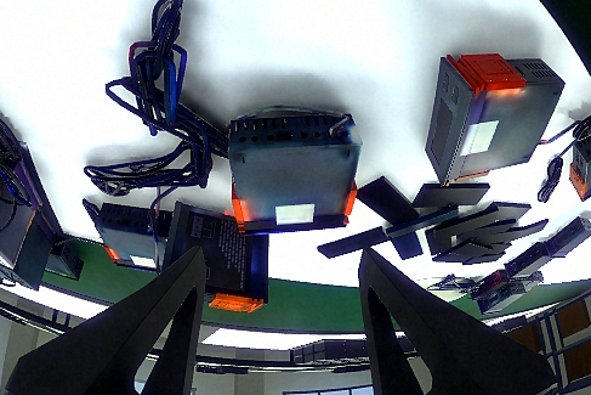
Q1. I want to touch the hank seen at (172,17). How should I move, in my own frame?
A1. Head 44 millimetres to the left, 85 millimetres up and 43 millimetres forward.

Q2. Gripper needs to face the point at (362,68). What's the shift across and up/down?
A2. Jog 43 millimetres to the right and 57 millimetres up.

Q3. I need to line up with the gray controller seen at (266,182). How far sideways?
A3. Estimate: 9 millimetres to the left.

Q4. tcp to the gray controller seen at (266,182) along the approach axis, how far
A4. About 71 millimetres.

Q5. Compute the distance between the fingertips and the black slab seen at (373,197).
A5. Roughly 146 millimetres.

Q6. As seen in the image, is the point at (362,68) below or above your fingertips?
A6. The point at (362,68) appears above the fingertips in the image.

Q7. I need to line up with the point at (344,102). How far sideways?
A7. That's 36 millimetres to the right.

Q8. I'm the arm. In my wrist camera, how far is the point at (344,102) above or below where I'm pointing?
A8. 35 millimetres up in the tool frame.

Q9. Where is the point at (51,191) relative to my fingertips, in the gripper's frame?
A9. The hand-frame displacement from the fingertips to the point at (51,191) is 229 millimetres to the left, 49 millimetres down and 120 millimetres forward.

